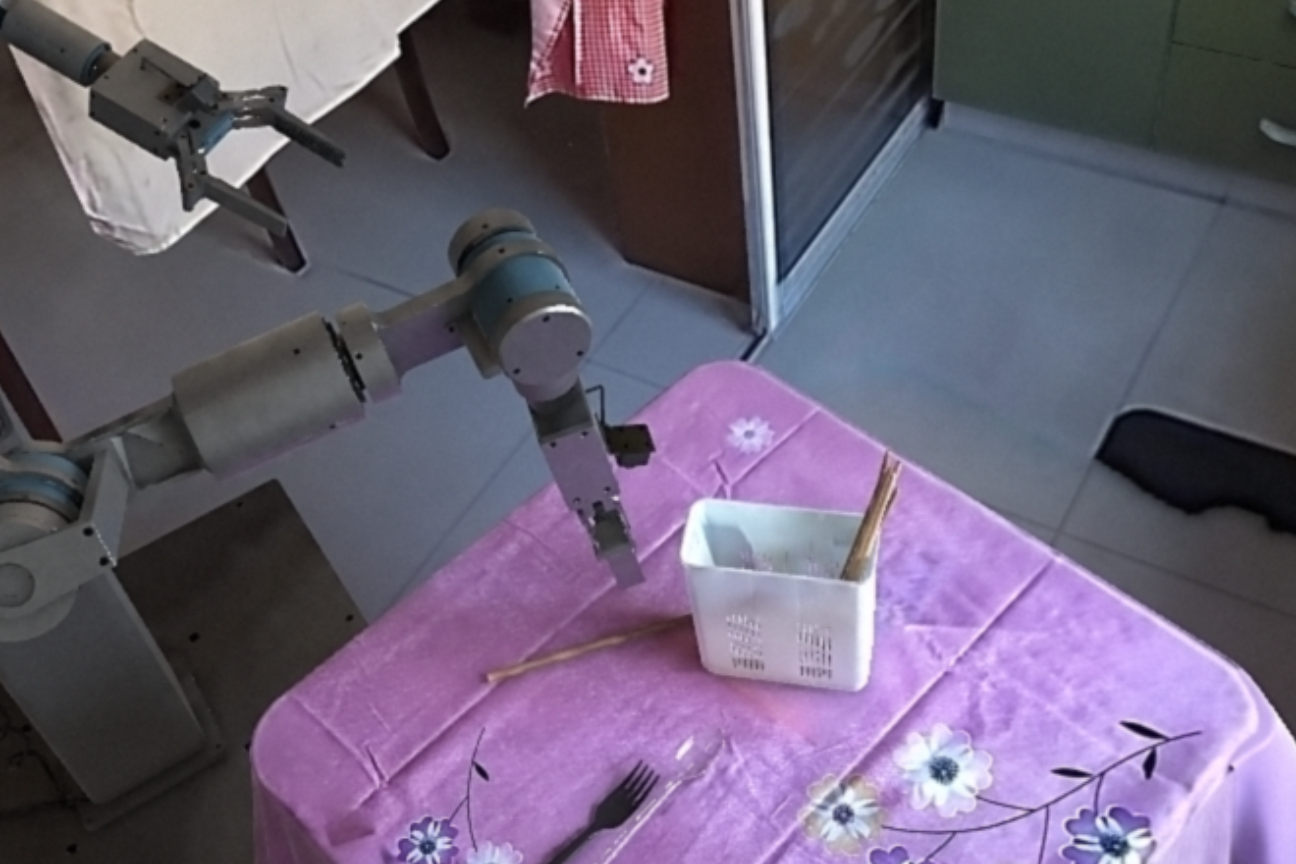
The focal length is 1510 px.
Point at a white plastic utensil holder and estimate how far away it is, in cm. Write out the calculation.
Position in the image: (833, 609)
Edges: (687, 584), (873, 603)
Span in the image = √((873 − 687)² + (603 − 584)²) = 187 px
Real span ≈ 14.4 cm
Depth = focal length × real span / span in the image = 1510 × 14.4 / 187 = 116.3 cm
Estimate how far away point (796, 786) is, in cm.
119.2
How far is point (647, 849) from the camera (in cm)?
117.2
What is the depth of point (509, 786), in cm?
122.5
